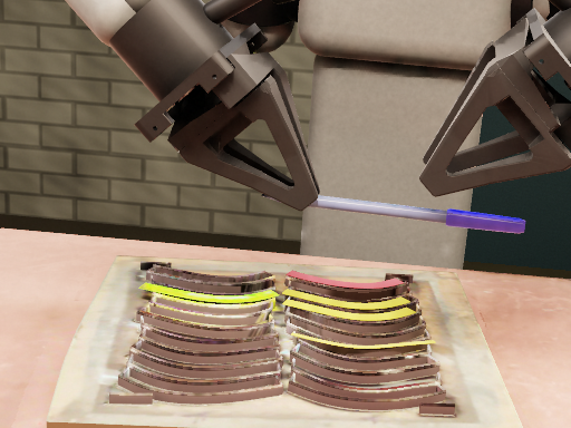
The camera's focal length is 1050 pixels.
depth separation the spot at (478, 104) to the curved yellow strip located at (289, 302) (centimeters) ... 14
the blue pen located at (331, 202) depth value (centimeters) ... 62
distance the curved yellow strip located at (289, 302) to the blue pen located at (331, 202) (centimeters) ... 10
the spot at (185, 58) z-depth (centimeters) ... 58
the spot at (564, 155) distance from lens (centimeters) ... 54
